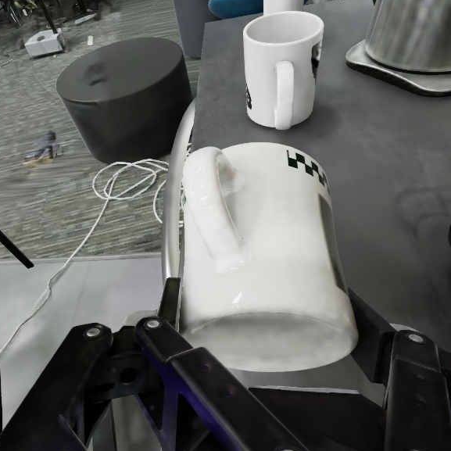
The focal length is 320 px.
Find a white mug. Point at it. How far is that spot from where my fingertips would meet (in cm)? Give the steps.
Where the fingertips would meet: pixel (253, 292), depth ≈ 16.2 cm
White mug: pixel (252, 257), depth ≈ 12.3 cm
Ahead = object depth - fingertip depth = 12.3 - 16.2 = -3.9 cm
Right of the fingertips ≈ -0.7 cm
Down from the fingertips ≈ -2.5 cm
Straight-line distance = sqrt(ahead^2 + right^2 + down^2) = sqrt((-3.9)^2 + (-0.7)^2 + (-2.5)^2) = 4.7 cm
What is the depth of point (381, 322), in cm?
12.1
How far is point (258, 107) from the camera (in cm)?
40.0
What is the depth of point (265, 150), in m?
0.16
